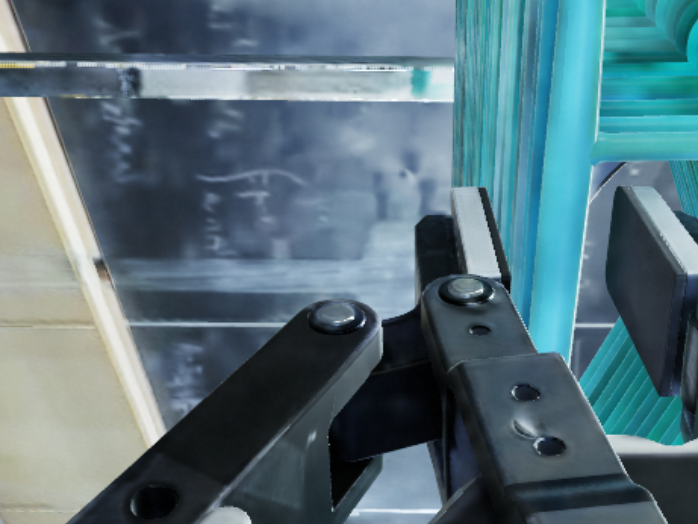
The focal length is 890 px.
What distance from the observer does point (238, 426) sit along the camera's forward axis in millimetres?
99

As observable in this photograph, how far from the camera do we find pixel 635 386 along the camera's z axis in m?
0.435

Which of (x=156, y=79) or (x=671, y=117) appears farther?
(x=156, y=79)

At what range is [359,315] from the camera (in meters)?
0.118

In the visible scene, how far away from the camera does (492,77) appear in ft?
0.801

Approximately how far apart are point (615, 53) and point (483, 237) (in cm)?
7.6

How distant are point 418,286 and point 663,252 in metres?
0.038

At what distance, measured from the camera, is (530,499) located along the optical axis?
77 mm

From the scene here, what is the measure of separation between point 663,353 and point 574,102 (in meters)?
0.045

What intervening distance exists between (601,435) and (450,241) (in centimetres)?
6.6

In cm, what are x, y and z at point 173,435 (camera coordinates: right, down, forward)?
(-1.9, 1.9, 9.8)

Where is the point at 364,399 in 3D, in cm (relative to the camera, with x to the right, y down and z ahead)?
(0.2, 1.8, 11.7)

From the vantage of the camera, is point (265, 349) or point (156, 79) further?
point (156, 79)

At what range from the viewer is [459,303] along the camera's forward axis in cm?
11.9

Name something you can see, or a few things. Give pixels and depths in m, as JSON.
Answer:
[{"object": "teal hanger", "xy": [585, 146], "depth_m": 0.154}]

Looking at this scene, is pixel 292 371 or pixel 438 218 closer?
pixel 292 371

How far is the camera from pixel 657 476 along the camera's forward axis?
91 mm

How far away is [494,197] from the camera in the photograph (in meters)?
0.244
